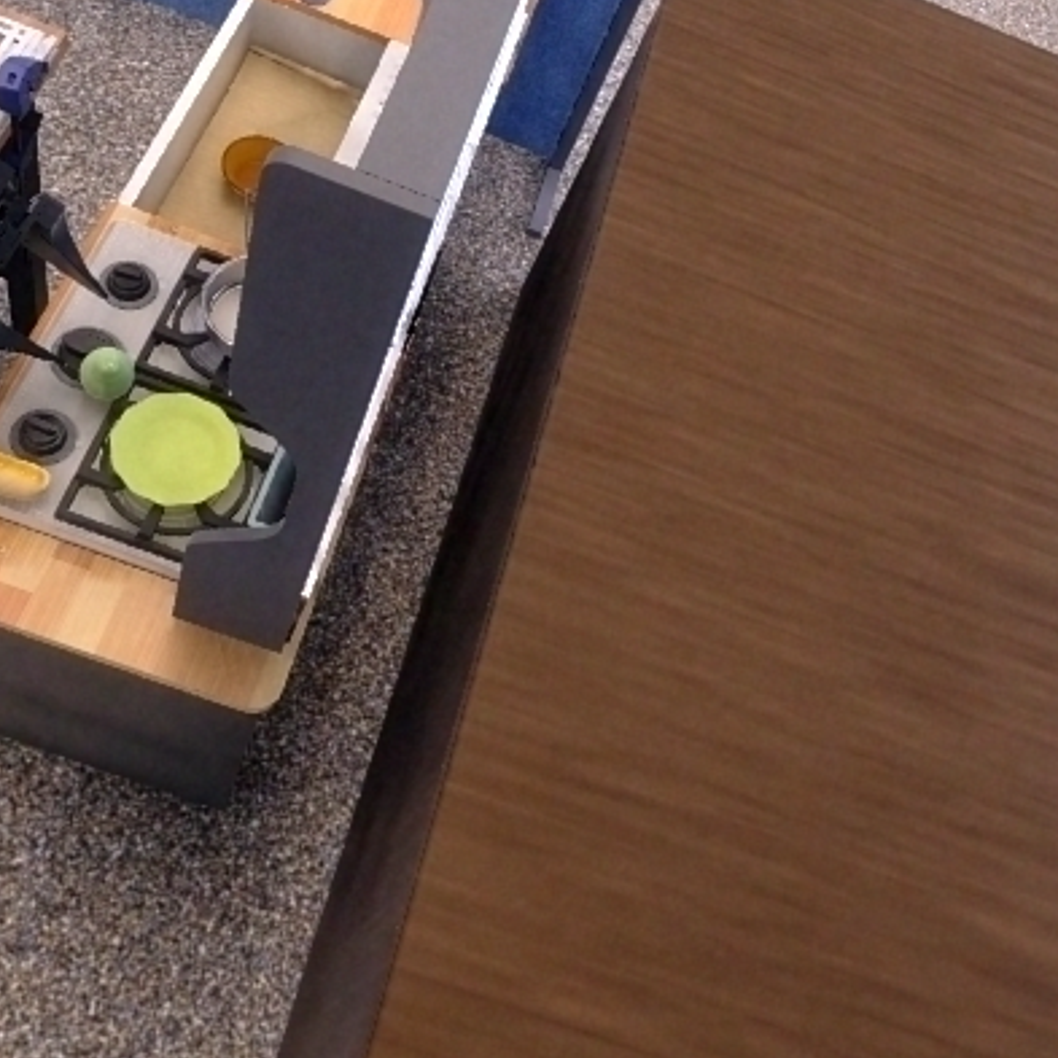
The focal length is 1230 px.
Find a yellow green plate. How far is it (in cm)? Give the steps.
Position in the image: (176, 456)
Edge pixels: (110, 449), (238, 449)
Size in pixels = 238 − 110 = 128 px
Actual size ≈ 9.5 cm
Depth = focal length × actual size ÷ size in pixels = 1230 × 9.5 ÷ 128 = 91.3 cm
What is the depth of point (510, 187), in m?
1.94
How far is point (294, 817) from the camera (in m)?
1.37
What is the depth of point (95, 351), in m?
0.95
